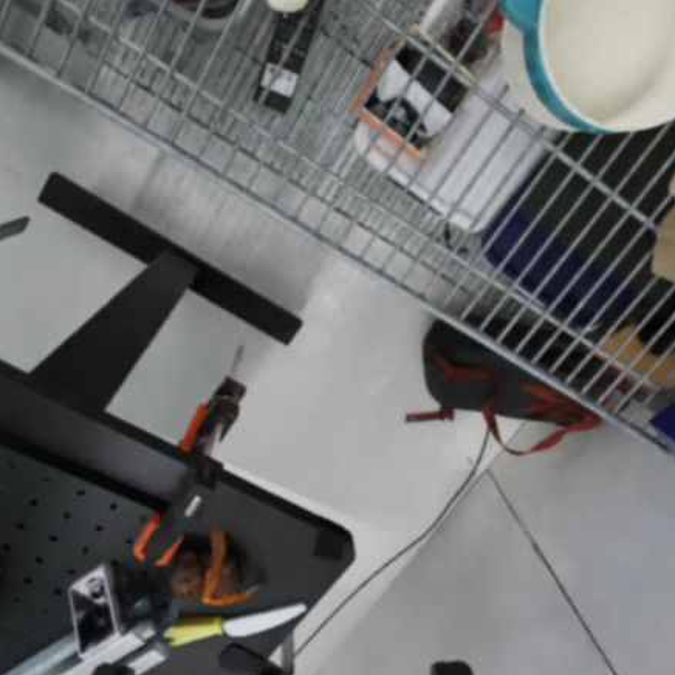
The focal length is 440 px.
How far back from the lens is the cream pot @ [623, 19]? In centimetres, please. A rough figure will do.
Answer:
In this image, the depth of the cream pot @ [623, 19] is roughly 29 cm.
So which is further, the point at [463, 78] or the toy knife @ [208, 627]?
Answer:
Depth comparison of the point at [463, 78] and the toy knife @ [208, 627]: the farther is the toy knife @ [208, 627].
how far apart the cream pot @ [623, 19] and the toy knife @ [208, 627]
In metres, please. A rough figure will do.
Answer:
Straight-line distance, the cream pot @ [623, 19] to the toy knife @ [208, 627]: 0.57 m.
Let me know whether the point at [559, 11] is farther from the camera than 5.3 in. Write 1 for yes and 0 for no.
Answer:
1
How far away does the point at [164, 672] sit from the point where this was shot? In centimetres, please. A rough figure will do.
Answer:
The distance from the camera to the point at [164, 672] is 44 cm.
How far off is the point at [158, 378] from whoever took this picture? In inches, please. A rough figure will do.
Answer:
Relative to the camera, the point at [158, 378] sits at a depth of 45 in.
